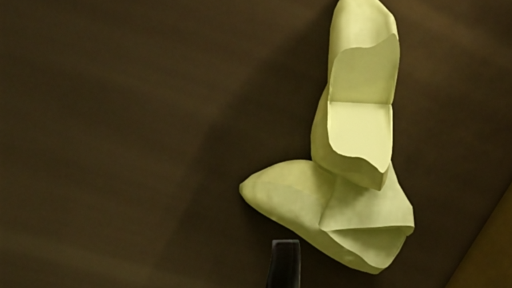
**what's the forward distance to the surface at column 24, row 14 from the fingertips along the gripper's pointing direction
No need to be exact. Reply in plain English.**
Approximately 8 centimetres.

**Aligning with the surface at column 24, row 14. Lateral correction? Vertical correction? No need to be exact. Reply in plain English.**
13 centimetres left and 7 centimetres up to line up with the surface at column 24, row 14.

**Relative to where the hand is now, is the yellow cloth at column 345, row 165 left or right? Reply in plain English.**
Left.

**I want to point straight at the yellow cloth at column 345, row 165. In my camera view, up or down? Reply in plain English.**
Camera frame says up.

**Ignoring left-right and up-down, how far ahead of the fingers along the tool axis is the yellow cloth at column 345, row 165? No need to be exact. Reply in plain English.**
About 6 centimetres.

